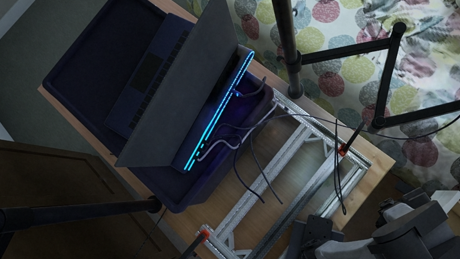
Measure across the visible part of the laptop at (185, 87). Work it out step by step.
Physical size ~ 35.2 cm
Endpoints: (139, 166), (229, 12)
Apparent size = sqrt((229 - 139)**2 + (166 - 12)**2) = 178 px
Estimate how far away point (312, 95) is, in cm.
136.9
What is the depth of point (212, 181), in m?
0.787
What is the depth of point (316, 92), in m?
1.321
